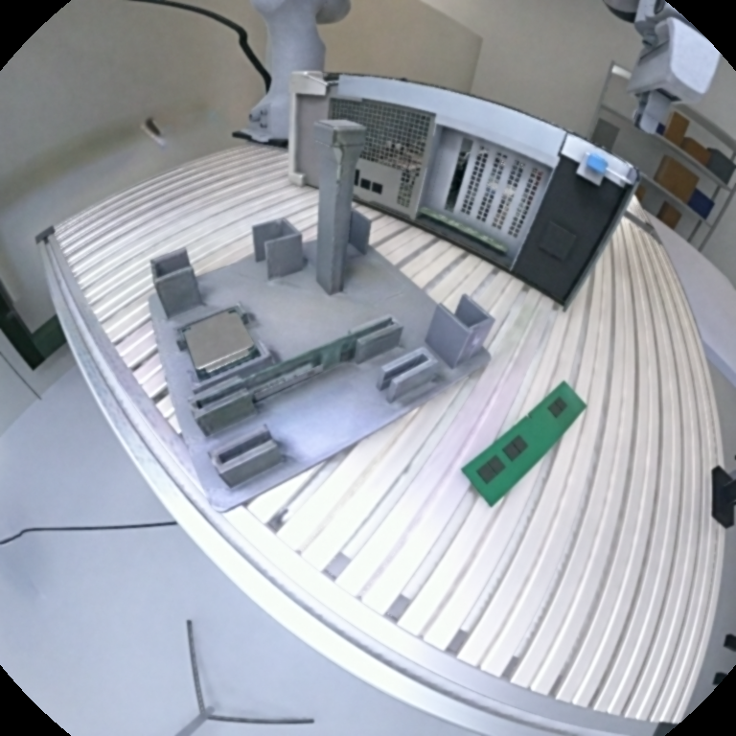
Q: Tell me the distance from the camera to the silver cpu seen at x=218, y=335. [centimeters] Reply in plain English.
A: Its depth is about 20.8 centimeters.
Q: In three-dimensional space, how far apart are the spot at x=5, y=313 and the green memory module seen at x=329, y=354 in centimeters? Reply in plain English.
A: My estimate is 134.5 centimeters.
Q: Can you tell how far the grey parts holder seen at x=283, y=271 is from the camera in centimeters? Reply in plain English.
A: About 27.0 centimeters from the camera.
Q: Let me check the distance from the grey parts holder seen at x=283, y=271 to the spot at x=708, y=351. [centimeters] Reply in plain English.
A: approx 71.9 centimeters
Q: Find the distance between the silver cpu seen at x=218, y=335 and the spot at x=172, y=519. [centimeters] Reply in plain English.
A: approx 93.4 centimeters
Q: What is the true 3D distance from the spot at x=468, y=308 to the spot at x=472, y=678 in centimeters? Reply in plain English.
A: It comes to 23.9 centimeters.
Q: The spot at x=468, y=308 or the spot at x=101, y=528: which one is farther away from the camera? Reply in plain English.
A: The spot at x=101, y=528 is the more distant one.
